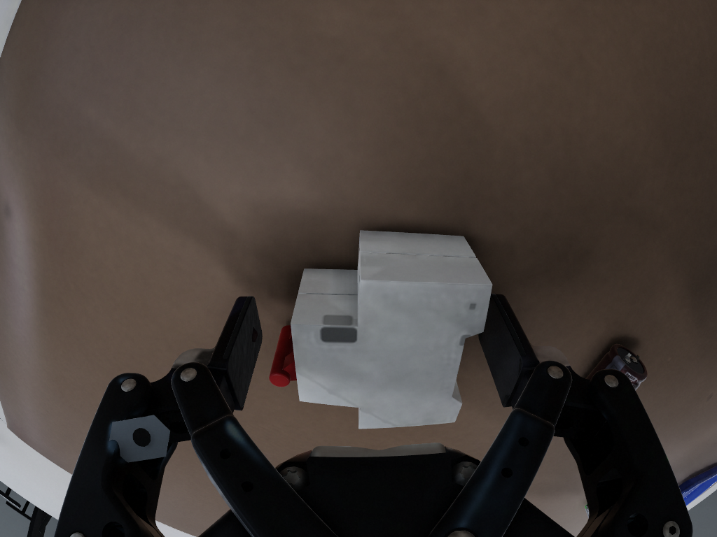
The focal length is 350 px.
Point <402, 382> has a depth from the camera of 12.5 cm.
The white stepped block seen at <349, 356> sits 11.8 cm from the camera.
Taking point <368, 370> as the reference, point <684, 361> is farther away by 6.5 cm.
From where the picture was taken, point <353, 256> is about 14.0 cm away.
